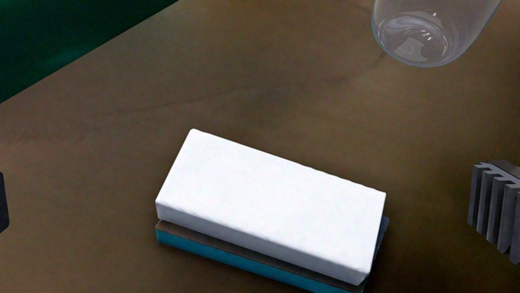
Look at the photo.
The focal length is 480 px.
<question>How far do I shift left or right to line up with the blue block at (183, 240)?</question>
<answer>3.1 centimeters left.</answer>
<question>In this camera frame, is the white block at (323, 231) above or below where the gripper is pointing, i.e. should it move up or down?</question>
<answer>Down.</answer>
<question>If I want the fingers aimed exactly at the point at (249, 41), how do I shift them without going forward?</question>
<answer>0.3 centimeters right and 2.2 centimeters up.</answer>
